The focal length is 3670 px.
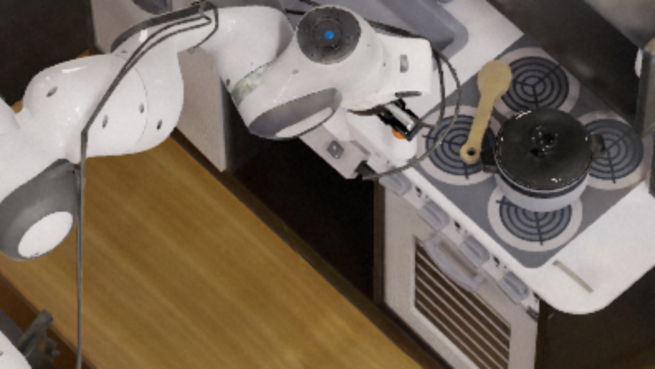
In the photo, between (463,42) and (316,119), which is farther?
(463,42)

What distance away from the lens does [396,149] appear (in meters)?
4.60

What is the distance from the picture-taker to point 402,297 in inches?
194.62

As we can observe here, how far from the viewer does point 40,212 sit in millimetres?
3851

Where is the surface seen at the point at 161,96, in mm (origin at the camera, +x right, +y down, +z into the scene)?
(-179, -94, 3959)

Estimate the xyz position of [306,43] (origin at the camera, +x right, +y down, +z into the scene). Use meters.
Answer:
(-0.023, -0.156, 4.089)

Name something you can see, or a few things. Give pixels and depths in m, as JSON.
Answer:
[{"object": "black pot lid", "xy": [530, 139], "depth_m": 4.540}, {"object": "wooden spoon", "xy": [490, 83], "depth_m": 4.663}, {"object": "grey pot", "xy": [553, 197], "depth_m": 4.535}]

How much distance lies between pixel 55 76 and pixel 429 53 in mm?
525

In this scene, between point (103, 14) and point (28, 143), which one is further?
point (103, 14)

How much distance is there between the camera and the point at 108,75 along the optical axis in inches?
154.21

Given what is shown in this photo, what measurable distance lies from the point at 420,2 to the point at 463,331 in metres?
0.45

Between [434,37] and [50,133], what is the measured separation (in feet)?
3.23

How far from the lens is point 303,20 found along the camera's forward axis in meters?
4.10

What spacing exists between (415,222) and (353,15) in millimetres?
685

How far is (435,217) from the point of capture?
4.63 m

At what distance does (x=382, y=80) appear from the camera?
165.29 inches

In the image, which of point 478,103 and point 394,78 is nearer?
point 394,78

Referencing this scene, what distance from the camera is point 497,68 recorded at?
15.346 feet
